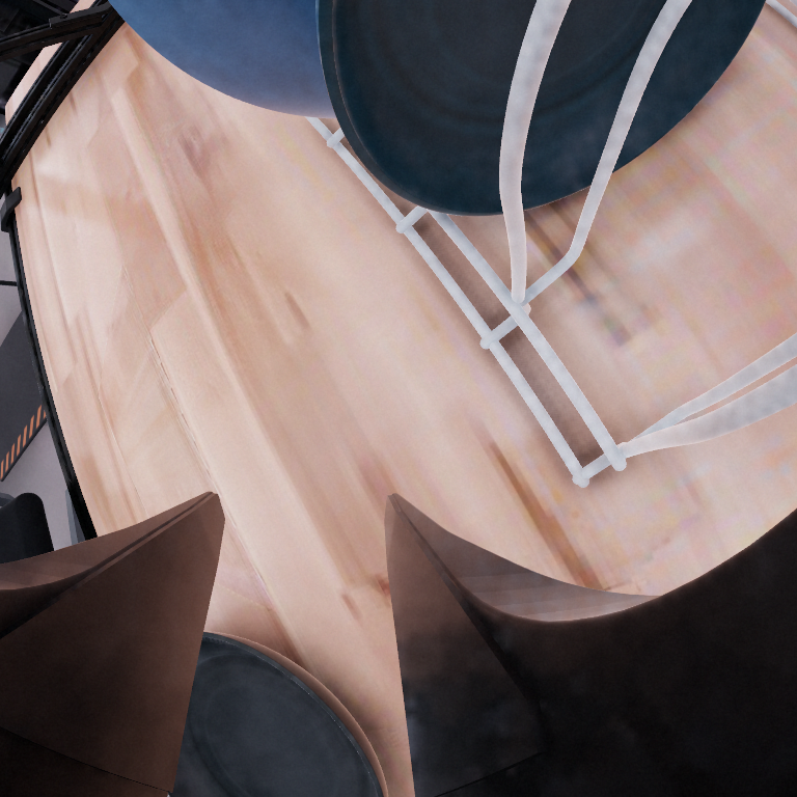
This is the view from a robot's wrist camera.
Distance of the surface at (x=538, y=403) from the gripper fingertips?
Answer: Roughly 0.123 metres.
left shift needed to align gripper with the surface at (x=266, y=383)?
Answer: Yes.
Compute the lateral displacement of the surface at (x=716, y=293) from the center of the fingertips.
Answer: 0.167 metres right.
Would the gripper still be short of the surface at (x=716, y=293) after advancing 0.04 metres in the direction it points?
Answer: Yes.
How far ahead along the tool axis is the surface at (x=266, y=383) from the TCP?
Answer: Roughly 0.140 metres.
